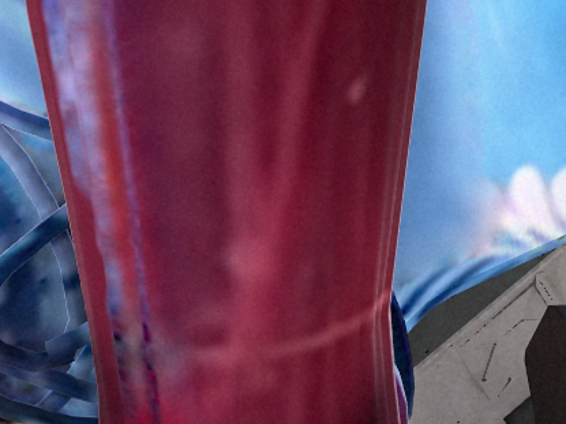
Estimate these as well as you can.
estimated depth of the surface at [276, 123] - 9.1 cm
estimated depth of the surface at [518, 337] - 76.1 cm
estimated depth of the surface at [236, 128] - 9.0 cm
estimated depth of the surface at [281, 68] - 9.0 cm
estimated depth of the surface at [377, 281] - 11.0 cm
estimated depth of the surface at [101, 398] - 11.1 cm
